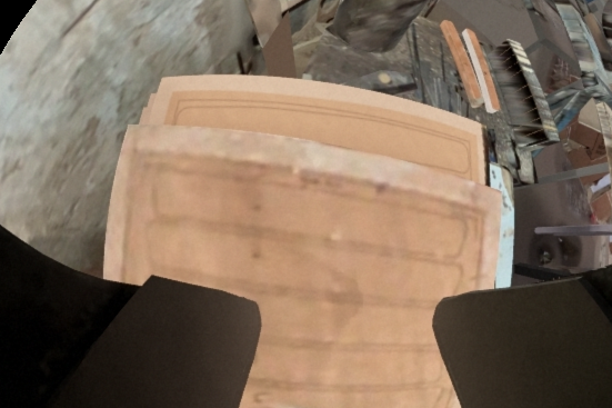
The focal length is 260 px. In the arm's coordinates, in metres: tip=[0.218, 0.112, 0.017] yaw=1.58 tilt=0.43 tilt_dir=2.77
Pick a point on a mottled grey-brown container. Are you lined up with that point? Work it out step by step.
Mottled grey-brown container: pixel (399, 0)
Spot straight below the gripper: (327, 272)
Gap right in the image ≈ 0.091 m
Gap up in the image ≈ 0.272 m
Image right, in the arm's axes = (cos(yaw), sin(yaw)) = (cos(1.58), sin(1.58)) = (-0.009, 1.000)
Image up, in the arm's axes = (-sin(yaw), cos(yaw)) = (-1.000, -0.009)
Move = gap right * image right + gap up * image up = 0.091 * (-0.009, 1.000) + 0.272 * (-1.000, -0.009) = (-0.273, 0.089) m
Goal = tip + move = (0.218, 0.112) + (-0.273, 0.089) = (-0.055, 0.201) m
Distance to move = sqrt((-0.273)^2 + 0.089^2) = 0.287 m
Lined up (within 0.02 m)? 0.287 >= 0.02, so no
